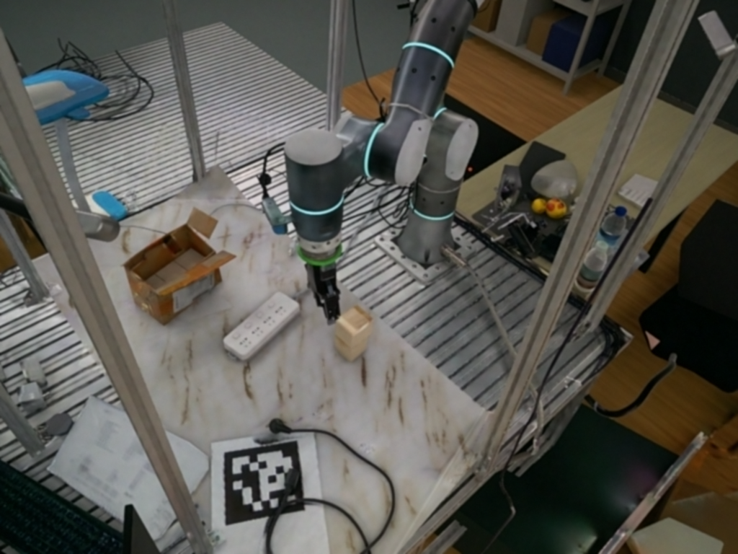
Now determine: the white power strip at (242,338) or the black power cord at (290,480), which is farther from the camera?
white power strip
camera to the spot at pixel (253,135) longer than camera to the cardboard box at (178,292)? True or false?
true
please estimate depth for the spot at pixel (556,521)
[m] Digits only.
1.75
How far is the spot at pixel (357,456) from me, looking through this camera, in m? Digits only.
1.27
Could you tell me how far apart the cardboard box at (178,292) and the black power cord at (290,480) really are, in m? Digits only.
0.54
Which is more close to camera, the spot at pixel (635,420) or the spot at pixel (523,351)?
spot at pixel (523,351)
